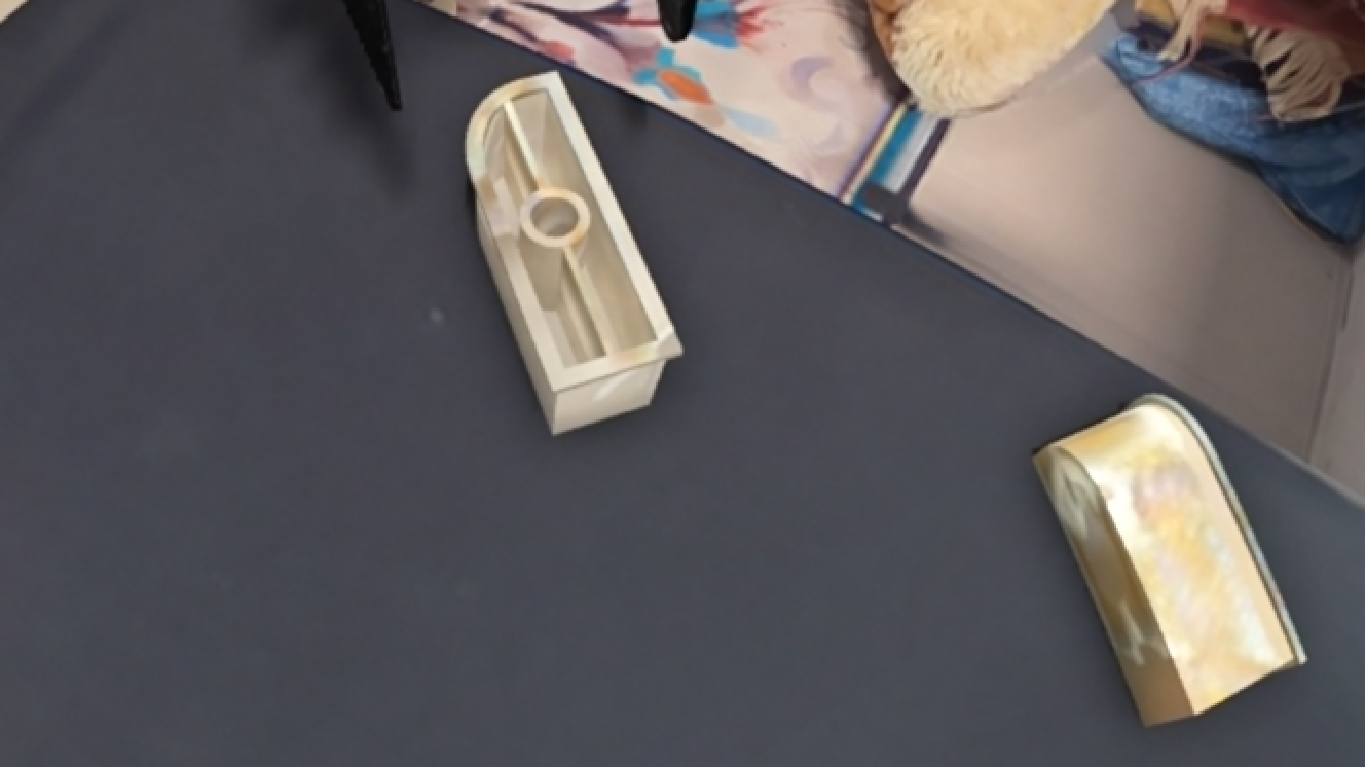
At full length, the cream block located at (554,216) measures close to 5.9 cm.
